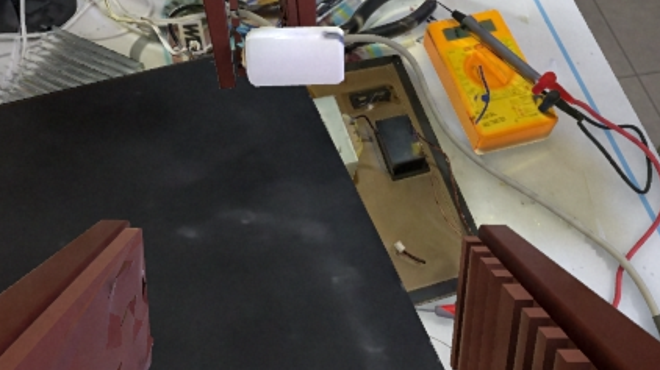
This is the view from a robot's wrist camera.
[request] What's the span of the small white block at pixel (x=310, y=60) along its longest direction? I need it in millimeters. Just the number.
[reply] 21
[request] Let me know the depth of the grey probe at pixel (x=469, y=22). I need it in millimeters. Just the number.
[reply] 483
[request] Please work out how wide the small white block at pixel (x=310, y=60) is. I need it in millimeters. Just the number.
[reply] 11
[request] What's the z-distance of the small white block at pixel (x=310, y=60) from the camera? I need it in millimeters. Just the number.
[reply] 117
[request] If I'm looking through this camera, how far away is the orange multimeter at pixel (x=451, y=52)? I need it in millimeters. Just the number.
[reply] 490
